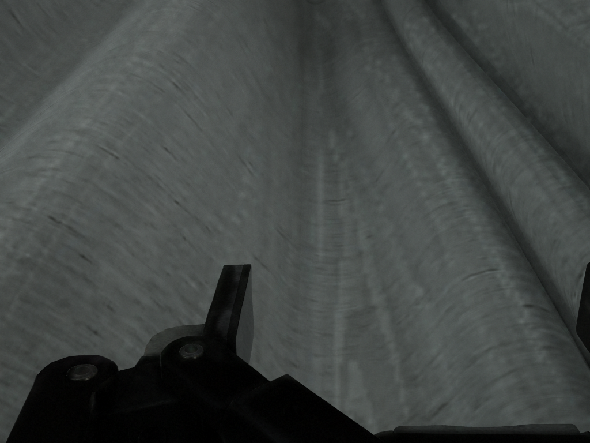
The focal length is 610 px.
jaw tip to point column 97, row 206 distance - 20.4 centimeters.
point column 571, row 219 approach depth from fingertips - 16.9 centimeters.
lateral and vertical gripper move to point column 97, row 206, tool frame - Left: 13.5 centimeters and down: 3.3 centimeters.
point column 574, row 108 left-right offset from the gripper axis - Right: 16.5 centimeters.
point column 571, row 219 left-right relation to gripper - Right.
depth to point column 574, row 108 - 42.8 centimeters.
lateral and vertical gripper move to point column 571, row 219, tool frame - Right: 12.6 centimeters and down: 4.7 centimeters.
